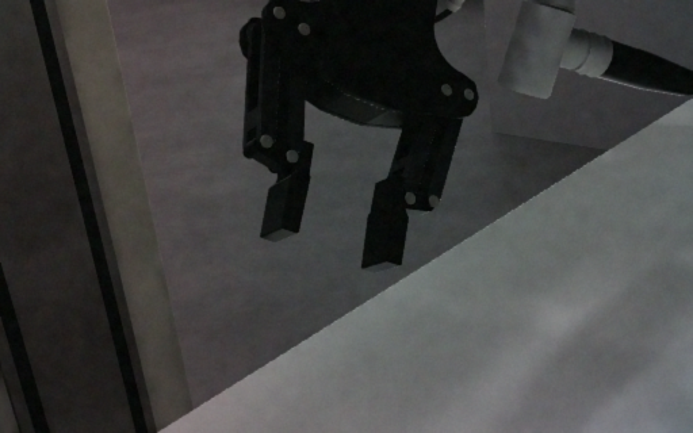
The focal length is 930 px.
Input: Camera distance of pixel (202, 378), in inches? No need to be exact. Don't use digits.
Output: Seventy-three inches.
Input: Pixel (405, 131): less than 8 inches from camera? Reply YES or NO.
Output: NO.
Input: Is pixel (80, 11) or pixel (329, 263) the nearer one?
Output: Pixel (80, 11).
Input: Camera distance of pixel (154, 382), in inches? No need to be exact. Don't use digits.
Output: Twenty-eight inches.
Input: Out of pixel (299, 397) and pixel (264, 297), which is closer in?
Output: Pixel (299, 397).
